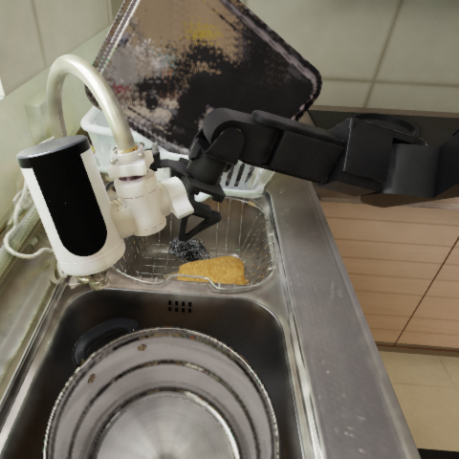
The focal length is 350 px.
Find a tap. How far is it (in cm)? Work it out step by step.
Location: (59, 203)
Edge pixels: (36, 207), (132, 134)
Size in pixels = sqrt((132 - 36)^2 + (207 - 134)^2) = 121 px
True size ≈ 10.6 cm
Distance = focal length * true size / size in pixels = 350 * 10.6 / 121 = 30.7 cm
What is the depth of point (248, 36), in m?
0.612
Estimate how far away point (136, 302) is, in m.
0.584
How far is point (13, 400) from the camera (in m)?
0.427
